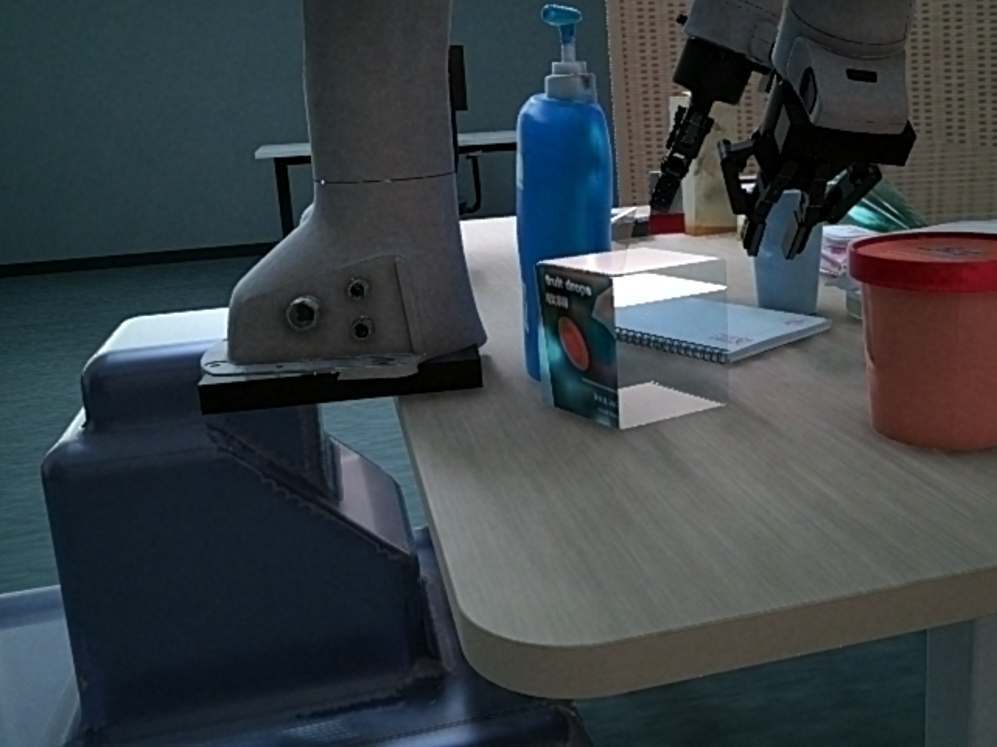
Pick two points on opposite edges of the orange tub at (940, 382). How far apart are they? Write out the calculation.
Actual span ≈ 9.6 cm
Opposite edges: (945, 449), (947, 292)
Span in pixels = sqrt((947 - 945)^2 + (449 - 292)^2) = 157 px
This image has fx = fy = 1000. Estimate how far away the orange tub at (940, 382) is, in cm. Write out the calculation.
Distance from the camera = focal length * actual span / span in pixels = 1000 * 9.6 / 157 = 61.1 cm
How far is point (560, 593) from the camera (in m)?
0.447
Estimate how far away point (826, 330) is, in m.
0.883
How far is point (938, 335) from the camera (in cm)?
57.4
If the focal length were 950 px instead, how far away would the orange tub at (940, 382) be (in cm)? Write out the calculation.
Distance from the camera = focal length * actual span / span in pixels = 950 * 9.6 / 157 = 58.1 cm
